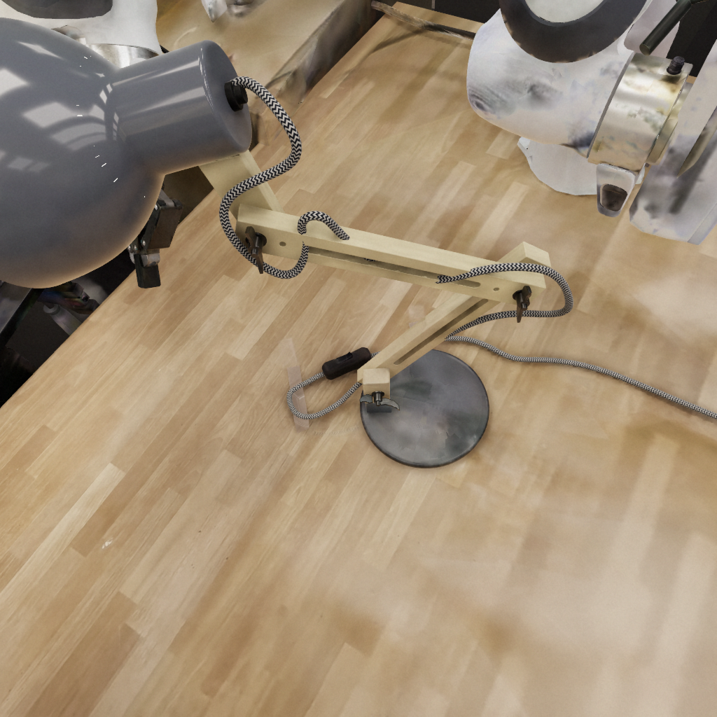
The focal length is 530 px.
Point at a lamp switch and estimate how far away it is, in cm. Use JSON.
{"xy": [360, 353], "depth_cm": 63.9}
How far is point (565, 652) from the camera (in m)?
0.490
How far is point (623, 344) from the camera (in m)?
0.638
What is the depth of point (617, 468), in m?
0.568
